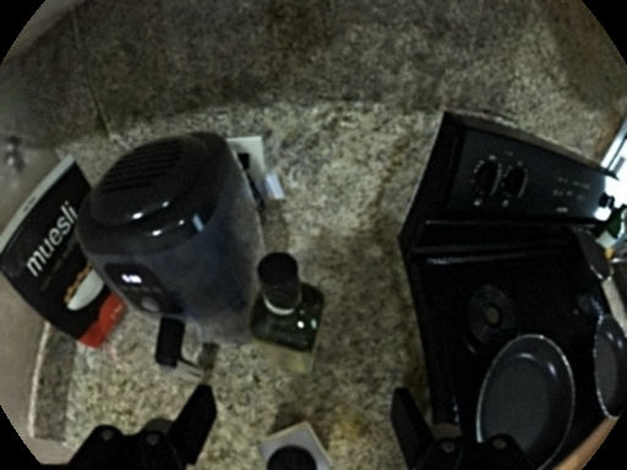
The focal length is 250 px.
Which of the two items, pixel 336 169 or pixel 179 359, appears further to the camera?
pixel 336 169

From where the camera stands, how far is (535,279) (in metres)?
0.440

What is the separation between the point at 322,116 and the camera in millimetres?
353

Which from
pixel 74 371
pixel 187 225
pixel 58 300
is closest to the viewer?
pixel 187 225

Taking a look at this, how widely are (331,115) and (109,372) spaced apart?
671mm

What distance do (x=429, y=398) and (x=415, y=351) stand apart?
9.9cm

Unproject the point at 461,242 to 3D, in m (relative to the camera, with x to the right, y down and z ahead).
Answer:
(0.328, 0.018, 0.479)

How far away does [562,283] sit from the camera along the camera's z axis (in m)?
0.425

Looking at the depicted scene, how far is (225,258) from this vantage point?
0.260 metres

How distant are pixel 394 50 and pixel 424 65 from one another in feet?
0.169

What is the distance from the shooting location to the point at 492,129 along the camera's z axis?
0.296 meters

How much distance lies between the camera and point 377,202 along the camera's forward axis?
19.78 inches

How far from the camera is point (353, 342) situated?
0.428 m

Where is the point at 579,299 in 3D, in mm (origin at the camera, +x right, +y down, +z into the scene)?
(747, 180, 377)

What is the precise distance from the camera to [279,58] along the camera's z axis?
0.905 ft

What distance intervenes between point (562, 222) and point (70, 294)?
117.5 cm

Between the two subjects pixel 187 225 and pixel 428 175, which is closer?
pixel 187 225
